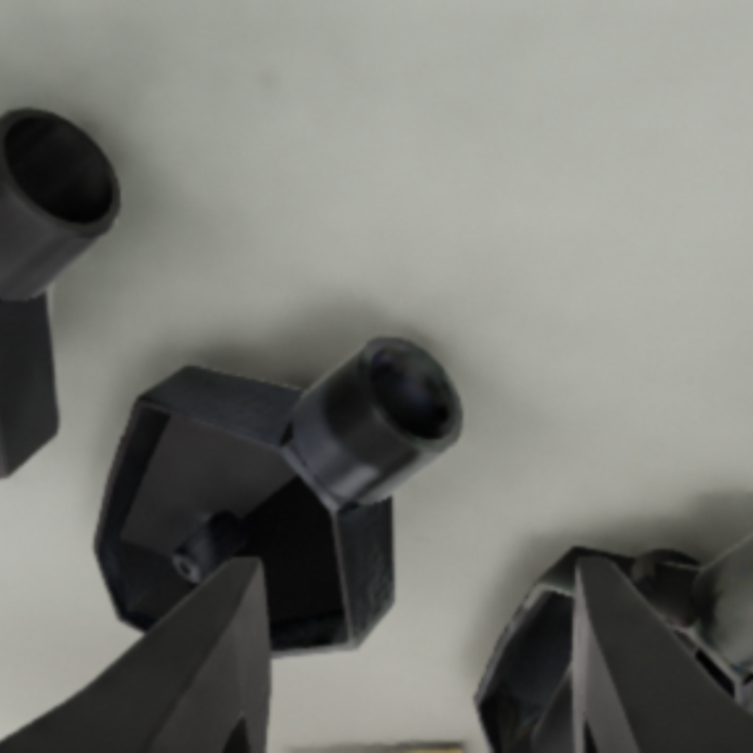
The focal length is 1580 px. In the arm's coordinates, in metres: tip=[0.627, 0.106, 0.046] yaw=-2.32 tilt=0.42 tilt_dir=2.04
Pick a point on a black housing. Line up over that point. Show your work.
Black housing: pixel (270, 485)
Spot straight below the gripper: (514, 134)
Error right in the picture ≈ -0.036 m
Error up in the picture ≈ -0.080 m
Picture right, in the arm's axes = (cos(yaw), sin(yaw)) = (cos(-2.32), sin(-2.32)) = (-0.681, -0.732)
Picture up, in the arm's axes = (-sin(yaw), cos(yaw)) = (0.732, -0.681)
Move = error right · picture right + error up · picture up = -0.036 · (-0.681, -0.732) + (-0.080) · (0.732, -0.681) = (-0.034, 0.081) m
Goal = tip + move = (0.627, 0.106) + (-0.034, 0.081) = (0.593, 0.187) m
Distance to move = √((-0.034)² + 0.081²) = 0.088 m
Already lined up (within 0.02 m)? 0.088 ≥ 0.02, so no
